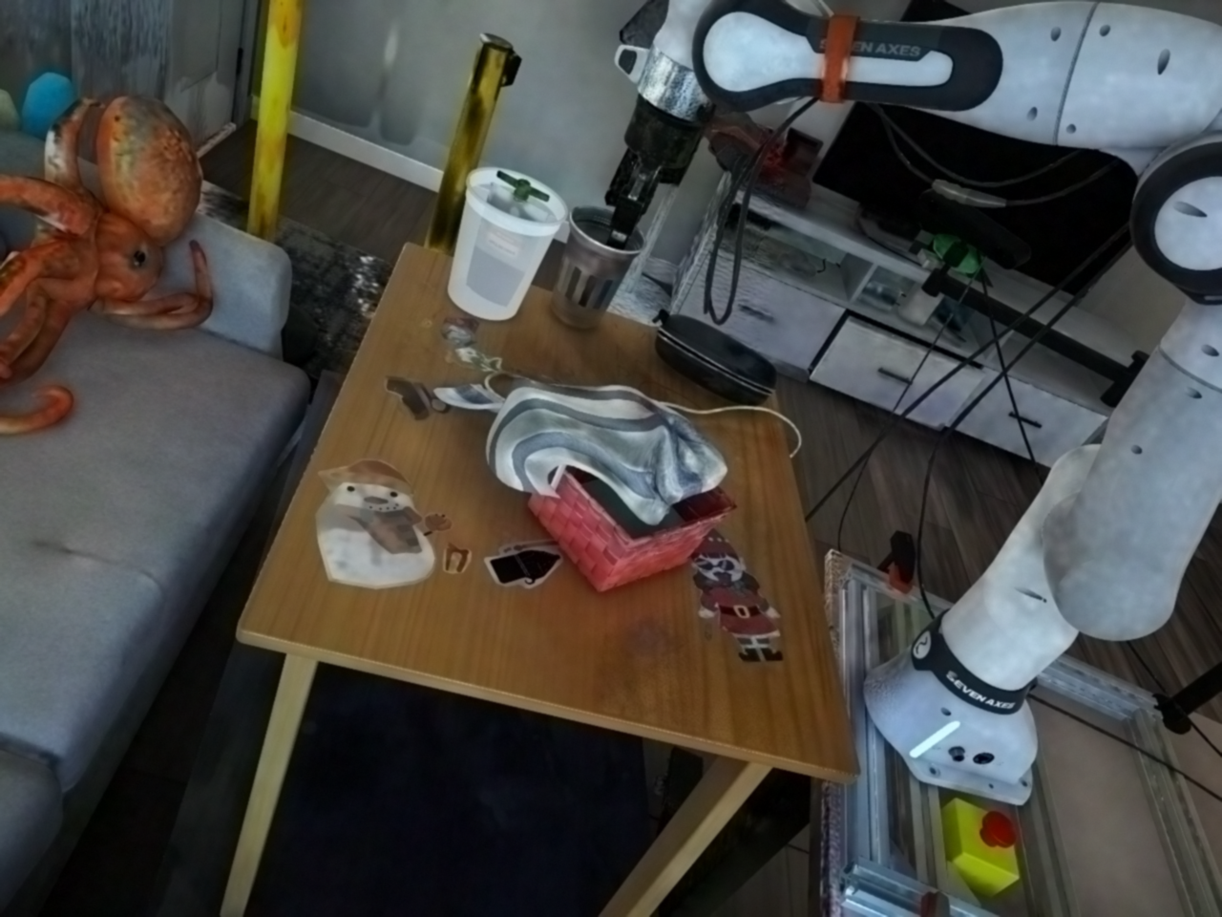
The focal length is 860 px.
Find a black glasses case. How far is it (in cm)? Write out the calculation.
Pixel: (731, 361)
Endpoints: (660, 330), (772, 394)
Apparent size = √((772 - 660)² + (394 - 330)²) = 129 px
Real size ≈ 15.7 cm
Distance = focal length × real size / apparent size = 860 × 15.7 / 129 = 104.7 cm
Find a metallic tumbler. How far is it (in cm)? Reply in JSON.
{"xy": [586, 271], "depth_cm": 100.5}
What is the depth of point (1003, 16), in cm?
69.2
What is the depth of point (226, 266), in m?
1.54
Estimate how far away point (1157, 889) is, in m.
1.05
